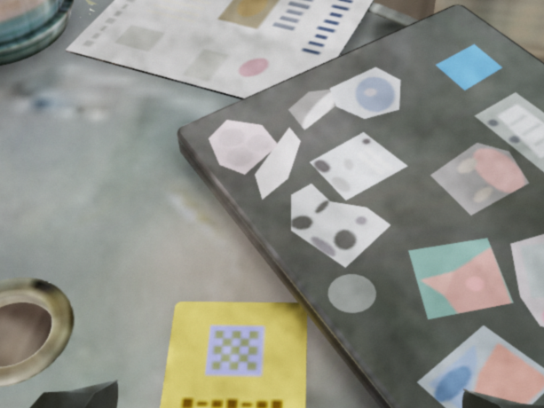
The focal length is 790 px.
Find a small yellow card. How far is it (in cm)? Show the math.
Location: (228, 359)
Endpoints: (165, 365), (305, 367)
Apparent span = √((305 - 165)² + (367 - 365)²) = 140 px
Actual span ≈ 7.8 cm
Distance = focal length · actual span / apparent span = 790 · 7.8 / 140 = 44.0 cm
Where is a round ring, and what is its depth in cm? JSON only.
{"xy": [19, 289], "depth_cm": 48.2}
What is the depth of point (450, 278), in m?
0.433
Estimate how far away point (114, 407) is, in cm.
21.9
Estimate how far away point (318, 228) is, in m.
0.464
